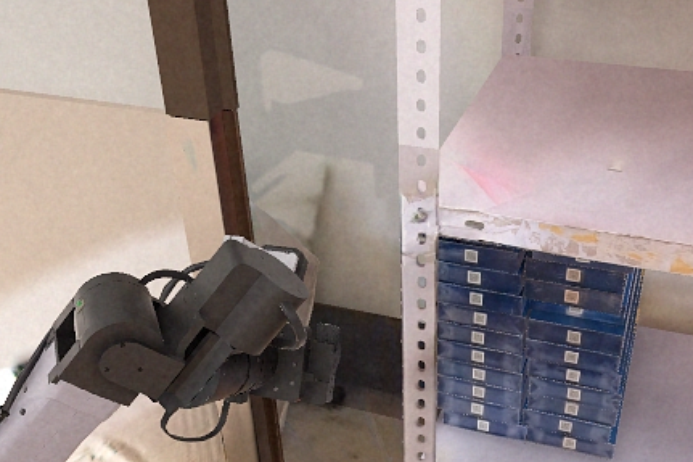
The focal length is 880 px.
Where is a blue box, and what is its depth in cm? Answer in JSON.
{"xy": [594, 277], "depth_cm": 89.6}
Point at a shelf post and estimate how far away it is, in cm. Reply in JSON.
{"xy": [412, 313], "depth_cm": 85.0}
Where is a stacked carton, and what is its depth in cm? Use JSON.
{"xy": [460, 316], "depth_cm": 98.3}
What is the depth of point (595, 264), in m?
0.89
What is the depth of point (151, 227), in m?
0.85
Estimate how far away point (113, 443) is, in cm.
106.8
